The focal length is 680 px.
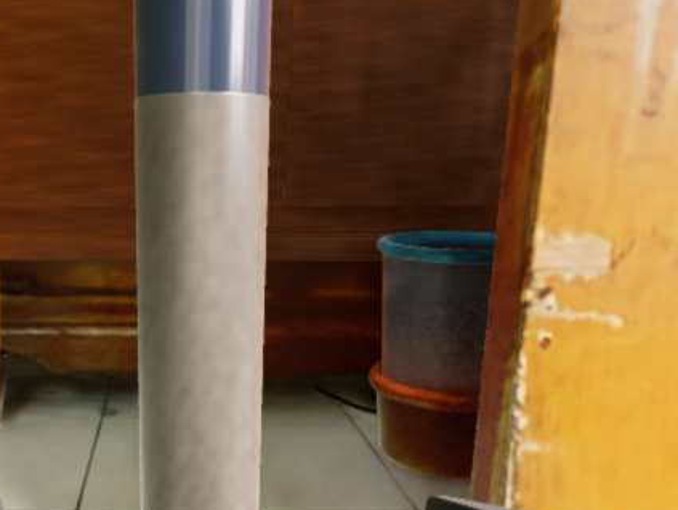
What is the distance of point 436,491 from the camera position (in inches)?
34.49

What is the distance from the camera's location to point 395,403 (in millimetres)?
922

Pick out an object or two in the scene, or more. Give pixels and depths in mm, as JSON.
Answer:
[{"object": "grey pole", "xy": [210, 507], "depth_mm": 120}]

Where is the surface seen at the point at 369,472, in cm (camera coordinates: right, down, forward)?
(3.2, 29.1, 91.2)

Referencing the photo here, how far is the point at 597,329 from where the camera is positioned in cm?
33.2

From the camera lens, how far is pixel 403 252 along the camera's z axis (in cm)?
87.6

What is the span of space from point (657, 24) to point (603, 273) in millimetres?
99

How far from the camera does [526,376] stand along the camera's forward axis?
1.075ft

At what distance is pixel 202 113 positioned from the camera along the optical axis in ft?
0.366

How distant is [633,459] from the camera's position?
34.6cm

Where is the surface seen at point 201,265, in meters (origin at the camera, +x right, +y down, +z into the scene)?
(-0.024, 0.002, 0.114)

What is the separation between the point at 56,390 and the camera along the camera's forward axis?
1126 millimetres
